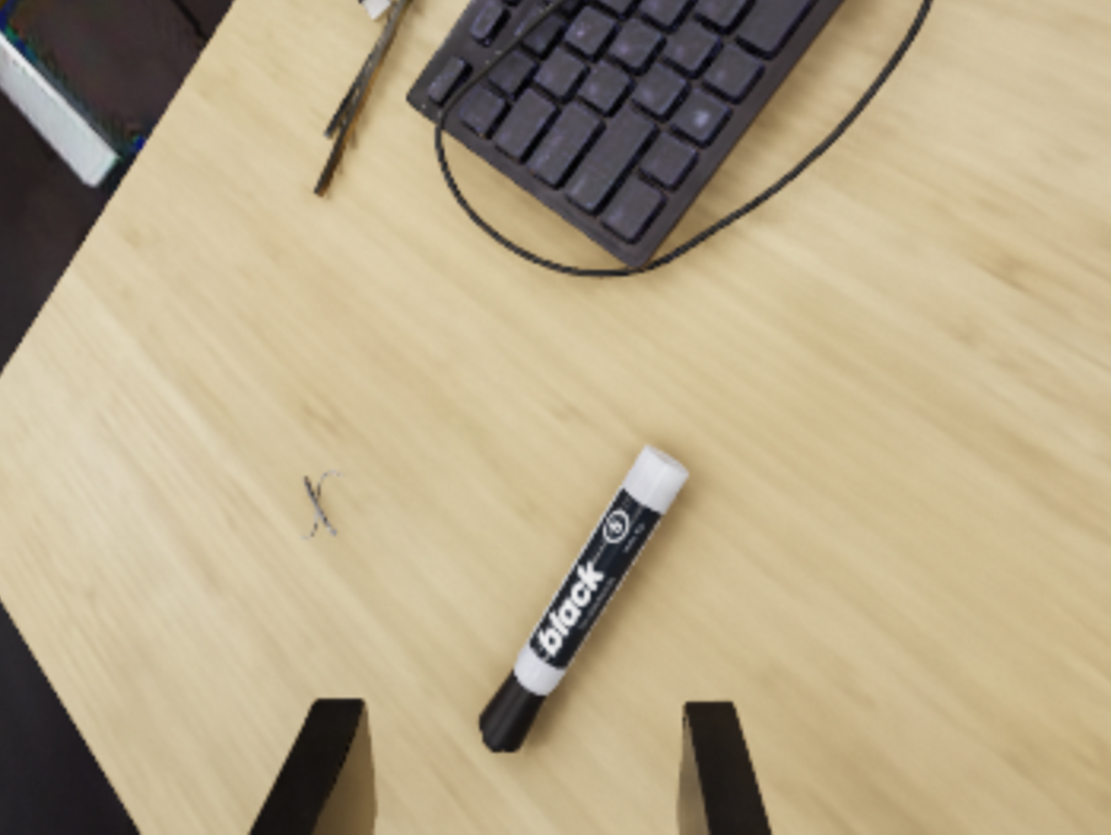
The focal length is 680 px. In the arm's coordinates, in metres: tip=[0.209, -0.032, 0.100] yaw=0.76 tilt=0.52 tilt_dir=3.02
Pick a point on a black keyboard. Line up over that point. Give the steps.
Black keyboard: at (630, 166)
Spot straight below the gripper: (705, 564)
Gap right in the image ≈ -0.020 m
Gap up in the image ≈ 0.143 m
Image right, in the arm's axes = (cos(yaw), sin(yaw)) = (cos(0.76), sin(0.76)) = (0.725, 0.689)
Image up, in the arm's axes = (-sin(yaw), cos(yaw)) = (-0.689, 0.725)
Move = gap right × image right + gap up × image up = -0.020 × (0.725, 0.689) + 0.143 × (-0.689, 0.725) = (-0.113, 0.090) m
New position = tip + move = (0.209, -0.032) + (-0.113, 0.090) = (0.096, 0.058) m
Length of the move = √((-0.113)² + 0.090²) = 0.144 m
Already lined up (within 0.02 m)? 0.144 ≥ 0.02, so no
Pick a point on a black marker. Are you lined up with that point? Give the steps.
Black marker: at (645, 484)
Spot straight below the gripper: (705, 564)
Gap right in the image ≈ -0.017 m
Gap up in the image ≈ 0.029 m
Image right, in the arm's axes = (cos(yaw), sin(yaw)) = (cos(0.76), sin(0.76)) = (0.725, 0.689)
Image up, in the arm's axes = (-sin(yaw), cos(yaw)) = (-0.689, 0.725)
Move = gap right × image right + gap up × image up = -0.017 × (0.725, 0.689) + 0.029 × (-0.689, 0.725) = (-0.032, 0.009) m
New position = tip + move = (0.209, -0.032) + (-0.032, 0.009) = (0.177, -0.023) m
Length of the move = √((-0.032)² + 0.009²) = 0.033 m
Lined up (within 0.02 m)? 0.033 ≥ 0.02, so no
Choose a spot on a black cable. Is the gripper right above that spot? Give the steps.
Black cable: at (439, 150)
Spot straight below the gripper: (705, 564)
Gap right in the image ≈ -0.089 m
Gap up in the image ≈ 0.151 m
Image right, in the arm's axes = (cos(yaw), sin(yaw)) = (cos(0.76), sin(0.76)) = (0.725, 0.689)
Image up, in the arm's axes = (-sin(yaw), cos(yaw)) = (-0.689, 0.725)
Move = gap right × image right + gap up × image up = -0.089 × (0.725, 0.689) + 0.151 × (-0.689, 0.725) = (-0.169, 0.048) m
New position = tip + move = (0.209, -0.032) + (-0.169, 0.048) = (0.040, 0.016) m
Length of the move = √((-0.169)² + 0.048²) = 0.176 m
Lined up (within 0.02 m)? 0.176 ≥ 0.02, so no
